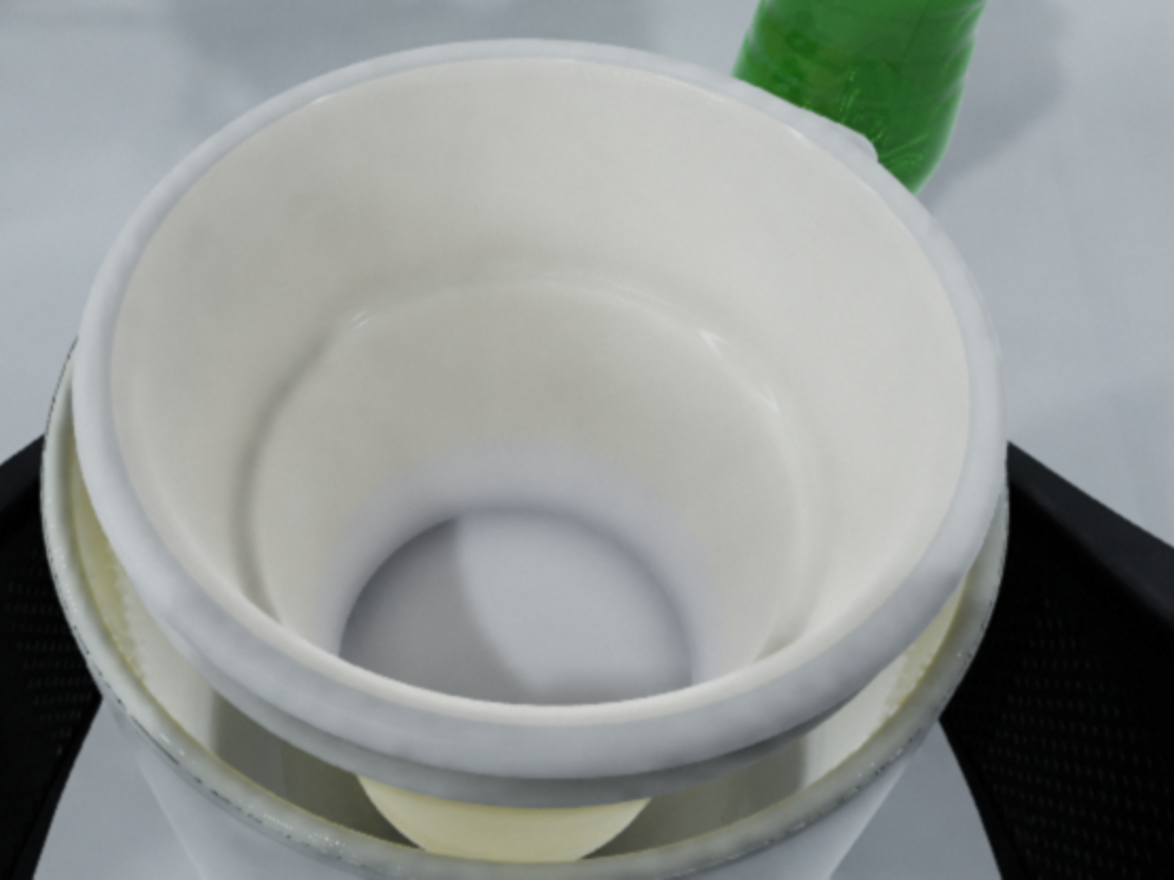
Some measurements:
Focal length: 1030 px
Side to side, the width of the cup at (386, 472) is about 7.0 centimetres.
The distance between the lens and the cup at (386, 472) is 13.7 centimetres.
